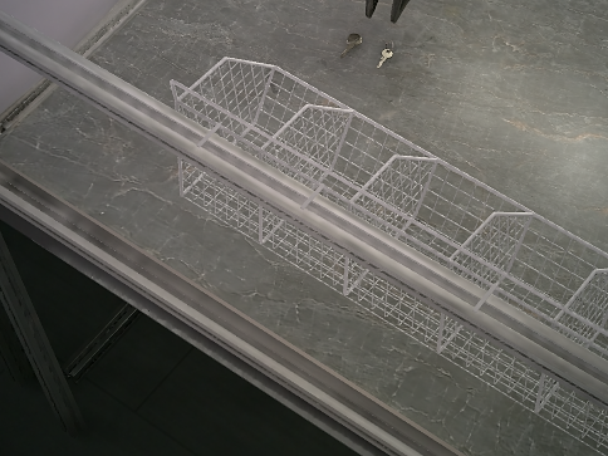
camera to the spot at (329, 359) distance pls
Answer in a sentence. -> Its depth is about 1.86 m.
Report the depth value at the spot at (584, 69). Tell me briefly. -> Maybe 2.06 m.
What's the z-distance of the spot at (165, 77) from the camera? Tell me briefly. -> Depth: 2.12 m.
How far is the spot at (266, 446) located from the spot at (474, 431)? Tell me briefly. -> Approximately 0.91 m.
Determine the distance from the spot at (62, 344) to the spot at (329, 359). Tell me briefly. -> Best guess: 1.04 m.
